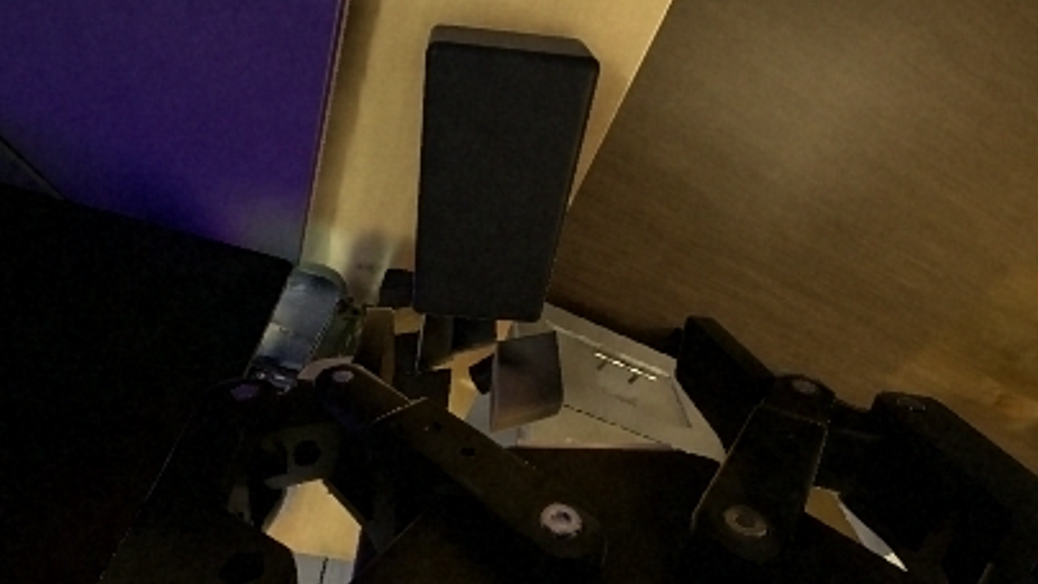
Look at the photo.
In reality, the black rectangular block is 0.073 m wide.
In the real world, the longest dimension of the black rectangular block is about 0.146 m.
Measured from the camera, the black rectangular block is 0.245 m away.
